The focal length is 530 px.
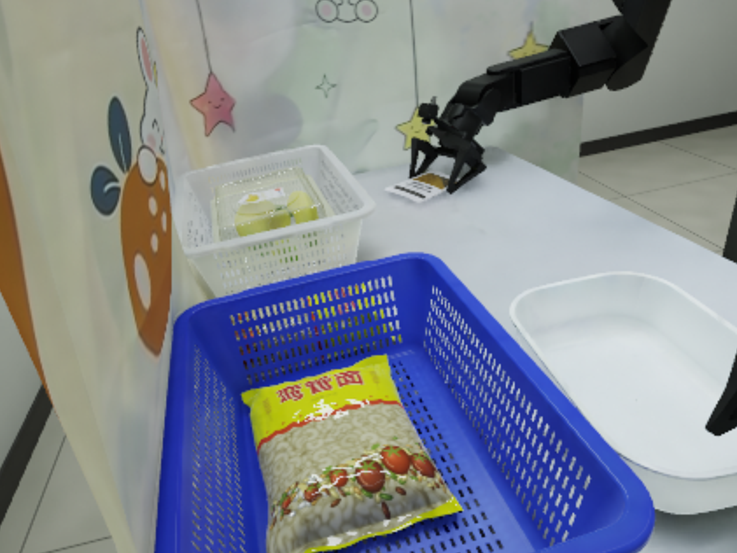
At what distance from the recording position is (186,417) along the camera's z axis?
1.265 feet

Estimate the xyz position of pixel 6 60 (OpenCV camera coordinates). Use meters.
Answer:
(-0.133, -0.080, 0.191)

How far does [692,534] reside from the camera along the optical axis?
37.5 cm

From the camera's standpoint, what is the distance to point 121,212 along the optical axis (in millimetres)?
309

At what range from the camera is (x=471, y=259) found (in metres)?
0.74

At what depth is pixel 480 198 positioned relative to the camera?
92.3cm

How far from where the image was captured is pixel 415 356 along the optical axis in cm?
56.7

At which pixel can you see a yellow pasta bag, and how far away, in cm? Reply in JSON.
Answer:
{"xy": [307, 431], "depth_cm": 44.3}

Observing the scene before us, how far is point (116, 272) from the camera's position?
0.29 metres

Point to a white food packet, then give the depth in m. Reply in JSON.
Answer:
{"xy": [440, 184], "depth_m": 0.968}

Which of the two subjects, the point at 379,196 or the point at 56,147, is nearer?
the point at 56,147

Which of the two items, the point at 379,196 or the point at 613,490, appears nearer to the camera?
the point at 613,490

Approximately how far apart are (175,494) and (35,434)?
5.288ft

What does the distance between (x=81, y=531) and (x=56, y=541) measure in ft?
0.19

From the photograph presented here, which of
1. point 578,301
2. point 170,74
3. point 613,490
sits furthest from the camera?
point 170,74

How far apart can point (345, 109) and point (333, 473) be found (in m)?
0.80

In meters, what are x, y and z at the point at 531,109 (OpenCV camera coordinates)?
(0.340, -0.350, 1.133)

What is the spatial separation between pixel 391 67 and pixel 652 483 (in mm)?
858

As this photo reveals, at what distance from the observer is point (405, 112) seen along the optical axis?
1.07 metres
